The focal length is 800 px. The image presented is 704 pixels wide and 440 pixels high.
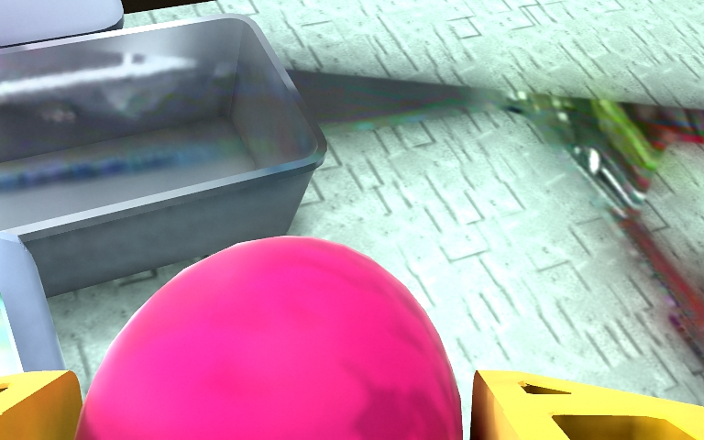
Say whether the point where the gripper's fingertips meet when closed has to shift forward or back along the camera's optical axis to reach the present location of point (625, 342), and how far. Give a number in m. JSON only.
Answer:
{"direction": "forward", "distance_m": 0.377}

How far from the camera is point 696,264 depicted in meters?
0.524

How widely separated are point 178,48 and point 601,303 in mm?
304

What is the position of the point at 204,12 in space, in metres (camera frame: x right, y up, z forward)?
(-0.113, 0.159, 0.617)

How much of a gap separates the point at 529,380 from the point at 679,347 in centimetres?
43.2

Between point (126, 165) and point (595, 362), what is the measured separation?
307 millimetres

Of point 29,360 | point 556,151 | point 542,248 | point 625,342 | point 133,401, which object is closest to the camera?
point 133,401

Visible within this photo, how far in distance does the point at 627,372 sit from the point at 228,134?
0.948 feet

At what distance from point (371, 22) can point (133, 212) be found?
1.028 feet

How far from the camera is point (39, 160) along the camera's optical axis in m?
0.495

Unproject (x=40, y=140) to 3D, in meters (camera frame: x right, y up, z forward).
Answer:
(-0.191, 0.049, 0.493)

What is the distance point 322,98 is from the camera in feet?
1.883

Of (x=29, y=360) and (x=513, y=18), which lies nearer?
(x=29, y=360)

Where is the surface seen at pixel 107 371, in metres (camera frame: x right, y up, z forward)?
(-0.026, -0.016, 0.084)

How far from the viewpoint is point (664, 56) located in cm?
66.7

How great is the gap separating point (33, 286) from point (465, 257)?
11.97 inches

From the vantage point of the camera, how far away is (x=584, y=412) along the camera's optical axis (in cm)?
7.7

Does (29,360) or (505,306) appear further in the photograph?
(505,306)

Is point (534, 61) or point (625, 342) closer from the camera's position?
point (625, 342)

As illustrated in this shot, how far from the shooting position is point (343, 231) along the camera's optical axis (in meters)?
0.499

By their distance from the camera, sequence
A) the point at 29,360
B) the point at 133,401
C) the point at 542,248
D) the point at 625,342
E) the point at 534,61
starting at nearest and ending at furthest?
1. the point at 133,401
2. the point at 29,360
3. the point at 625,342
4. the point at 542,248
5. the point at 534,61

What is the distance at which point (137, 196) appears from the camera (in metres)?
0.488

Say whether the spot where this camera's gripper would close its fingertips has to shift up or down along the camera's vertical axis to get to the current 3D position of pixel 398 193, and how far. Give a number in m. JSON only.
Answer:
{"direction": "up", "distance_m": 0.040}

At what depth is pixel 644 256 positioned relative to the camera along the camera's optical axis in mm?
522

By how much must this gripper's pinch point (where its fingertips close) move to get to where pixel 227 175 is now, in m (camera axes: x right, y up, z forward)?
(-0.069, 0.051, 0.410)

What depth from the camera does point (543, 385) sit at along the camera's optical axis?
0.287 feet

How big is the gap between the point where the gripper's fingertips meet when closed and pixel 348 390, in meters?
0.025
